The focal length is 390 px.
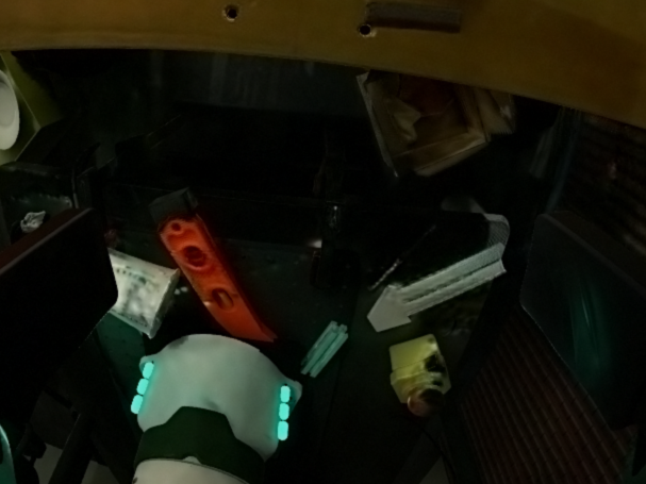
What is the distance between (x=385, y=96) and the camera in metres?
0.94

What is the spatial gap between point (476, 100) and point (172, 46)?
887mm

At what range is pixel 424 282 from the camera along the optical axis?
1.322ft

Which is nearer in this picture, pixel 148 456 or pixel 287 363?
pixel 148 456

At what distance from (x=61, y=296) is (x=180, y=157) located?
40.58 inches

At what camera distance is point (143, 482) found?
25.1cm

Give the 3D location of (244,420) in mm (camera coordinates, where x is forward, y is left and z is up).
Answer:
(328, 71, -167)

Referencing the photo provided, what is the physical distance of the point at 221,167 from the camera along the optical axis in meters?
1.01

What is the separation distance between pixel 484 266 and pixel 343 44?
29.4cm

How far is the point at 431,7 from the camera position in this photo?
0.623 feet

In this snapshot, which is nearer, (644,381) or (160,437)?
(644,381)

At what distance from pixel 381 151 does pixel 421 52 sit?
0.91 metres

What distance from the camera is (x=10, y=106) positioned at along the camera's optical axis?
2.502 ft

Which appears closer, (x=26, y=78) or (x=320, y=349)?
(x=320, y=349)

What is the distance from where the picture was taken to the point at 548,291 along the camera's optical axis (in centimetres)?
6.4

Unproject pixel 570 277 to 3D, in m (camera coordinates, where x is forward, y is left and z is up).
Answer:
(0.057, -0.042, -0.008)

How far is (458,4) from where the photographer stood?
7.52 inches
